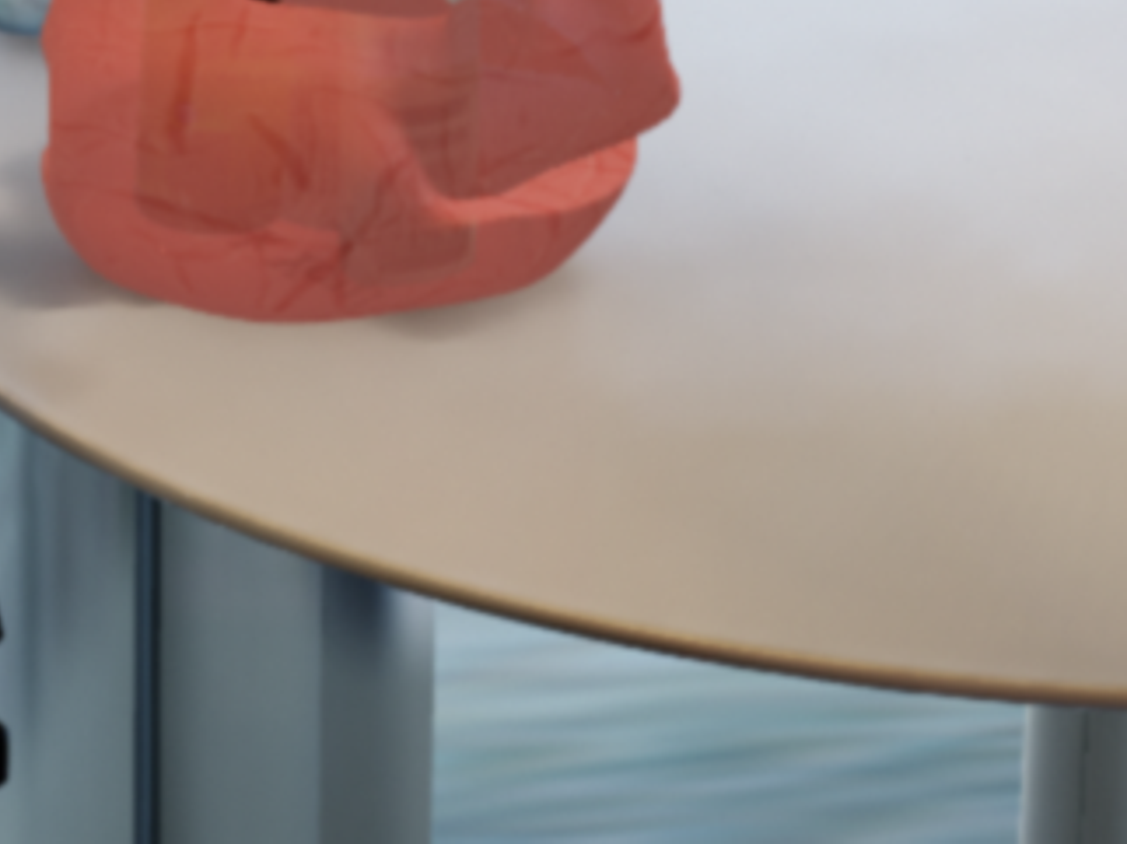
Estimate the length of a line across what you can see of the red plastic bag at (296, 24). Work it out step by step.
Actual size ≈ 20.0 cm
Opposite edges: (42, 24), (665, 24)
Size in the image = 665 - 42 = 623 px
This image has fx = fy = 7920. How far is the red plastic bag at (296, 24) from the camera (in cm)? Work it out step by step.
Depth = focal length * actual size / size in the image = 7920 * 20.0 / 623 = 254.3 cm
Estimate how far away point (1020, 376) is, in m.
2.509
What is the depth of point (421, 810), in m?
3.701
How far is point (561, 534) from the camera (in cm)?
239.6
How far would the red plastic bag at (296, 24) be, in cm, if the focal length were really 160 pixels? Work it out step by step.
Depth = focal length * actual size / size in the image = 160 * 20.0 / 623 = 5.1 cm
